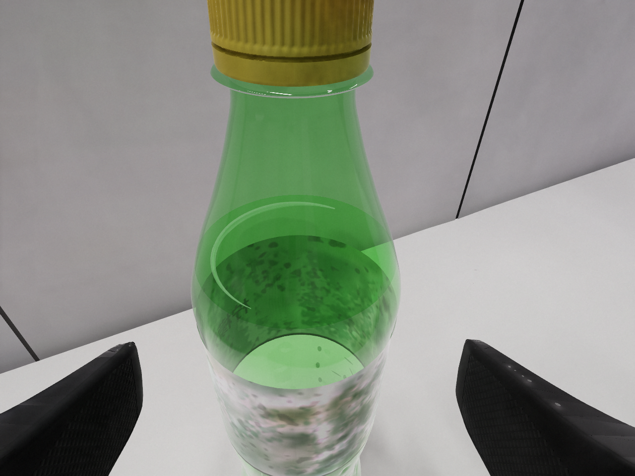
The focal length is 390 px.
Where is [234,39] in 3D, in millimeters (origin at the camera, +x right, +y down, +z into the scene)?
(-14, -33, 64)

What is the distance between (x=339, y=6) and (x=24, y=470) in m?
0.098

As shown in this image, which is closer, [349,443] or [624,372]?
[349,443]

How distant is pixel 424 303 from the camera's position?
13.08 inches

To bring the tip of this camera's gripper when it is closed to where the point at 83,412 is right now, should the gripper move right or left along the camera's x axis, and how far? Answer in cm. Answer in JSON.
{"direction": "left", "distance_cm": 4.9}

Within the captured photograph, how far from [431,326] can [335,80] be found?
0.279m

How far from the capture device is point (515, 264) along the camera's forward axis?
373mm

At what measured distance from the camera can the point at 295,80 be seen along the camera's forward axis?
65mm

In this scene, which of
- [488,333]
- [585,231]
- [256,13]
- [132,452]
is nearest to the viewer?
[256,13]

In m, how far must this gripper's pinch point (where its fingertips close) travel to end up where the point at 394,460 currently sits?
0.155

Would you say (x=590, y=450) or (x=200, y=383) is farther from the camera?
(x=200, y=383)

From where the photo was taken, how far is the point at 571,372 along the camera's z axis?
28.3cm

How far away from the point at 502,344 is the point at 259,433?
245mm

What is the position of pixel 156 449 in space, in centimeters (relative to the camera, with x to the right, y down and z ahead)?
(-9.8, 12.9, 23.7)

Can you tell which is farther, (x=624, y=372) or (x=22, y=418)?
(x=624, y=372)

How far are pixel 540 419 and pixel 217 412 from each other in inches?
8.69

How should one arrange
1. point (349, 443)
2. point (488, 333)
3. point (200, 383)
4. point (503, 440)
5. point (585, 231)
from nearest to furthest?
1. point (503, 440)
2. point (349, 443)
3. point (200, 383)
4. point (488, 333)
5. point (585, 231)

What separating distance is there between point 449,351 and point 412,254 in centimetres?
11.2

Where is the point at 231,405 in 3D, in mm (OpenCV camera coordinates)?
(-26, 50, 116)

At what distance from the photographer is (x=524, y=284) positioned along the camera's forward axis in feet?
1.154

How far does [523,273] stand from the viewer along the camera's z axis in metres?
0.362

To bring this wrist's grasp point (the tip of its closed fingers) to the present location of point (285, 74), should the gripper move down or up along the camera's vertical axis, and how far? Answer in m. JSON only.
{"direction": "up", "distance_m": 0.068}

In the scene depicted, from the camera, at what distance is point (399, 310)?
0.325 m

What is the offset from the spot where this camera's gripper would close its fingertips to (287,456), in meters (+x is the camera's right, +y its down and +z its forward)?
(-0.004, 0.029, 0.001)

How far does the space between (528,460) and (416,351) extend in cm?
21.3

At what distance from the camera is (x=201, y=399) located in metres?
0.262

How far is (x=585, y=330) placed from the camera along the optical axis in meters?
0.312
